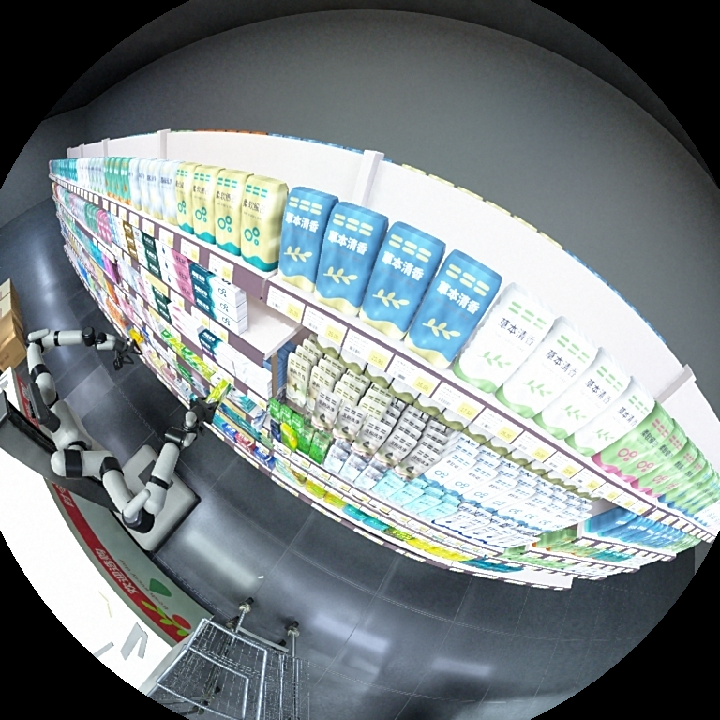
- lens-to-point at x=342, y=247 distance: 407 mm
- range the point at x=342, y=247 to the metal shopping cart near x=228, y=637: 1733 mm
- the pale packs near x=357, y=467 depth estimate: 886 mm
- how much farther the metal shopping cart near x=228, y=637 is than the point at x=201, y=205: 260 mm
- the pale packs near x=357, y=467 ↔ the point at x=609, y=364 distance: 791 mm
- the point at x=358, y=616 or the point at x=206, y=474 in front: the point at x=358, y=616
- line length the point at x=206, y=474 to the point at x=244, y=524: 388 mm
